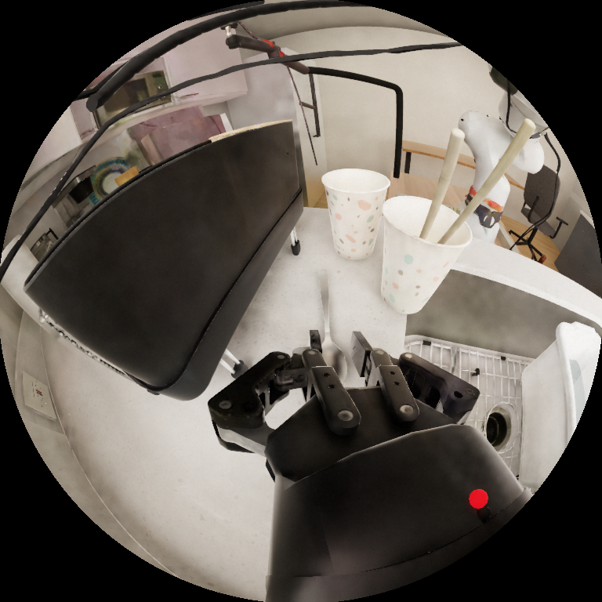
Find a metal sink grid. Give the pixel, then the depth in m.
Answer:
(503, 358), 0.334 m

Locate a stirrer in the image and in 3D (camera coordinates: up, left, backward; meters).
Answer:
(473, 204), at (0.050, -0.090, -0.074)

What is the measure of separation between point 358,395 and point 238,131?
0.22 m

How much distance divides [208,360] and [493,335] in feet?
1.79

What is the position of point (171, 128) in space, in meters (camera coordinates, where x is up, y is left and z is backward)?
(0.868, 0.651, -0.645)

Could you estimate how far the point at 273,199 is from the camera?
18.9 cm

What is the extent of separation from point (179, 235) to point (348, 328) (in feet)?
0.60

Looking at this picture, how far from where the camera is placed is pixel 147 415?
0.18 meters

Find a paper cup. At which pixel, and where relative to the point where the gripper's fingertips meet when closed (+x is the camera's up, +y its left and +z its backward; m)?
(354, 189), offset (0.195, -0.051, -0.097)

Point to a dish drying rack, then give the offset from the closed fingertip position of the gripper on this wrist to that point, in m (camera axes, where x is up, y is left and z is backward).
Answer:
(195, 374), offset (-0.015, 0.097, 0.048)

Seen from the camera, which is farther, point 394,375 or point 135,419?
point 135,419

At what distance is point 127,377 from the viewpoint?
0.15m

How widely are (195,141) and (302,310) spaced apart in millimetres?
1198

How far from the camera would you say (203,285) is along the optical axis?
122 millimetres

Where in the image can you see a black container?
(185, 232)

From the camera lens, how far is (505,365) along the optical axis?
33.9 centimetres

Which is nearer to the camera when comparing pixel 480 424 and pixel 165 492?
pixel 165 492

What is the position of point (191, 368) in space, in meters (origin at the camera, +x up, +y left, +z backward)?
(-0.043, 0.070, -0.117)

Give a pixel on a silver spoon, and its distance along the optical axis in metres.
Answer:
(335, 353), 0.202 metres

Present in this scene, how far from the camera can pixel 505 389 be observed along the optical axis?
31.0cm

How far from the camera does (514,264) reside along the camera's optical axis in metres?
0.24

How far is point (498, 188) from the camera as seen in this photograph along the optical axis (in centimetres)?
29.9

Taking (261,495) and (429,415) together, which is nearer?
(429,415)
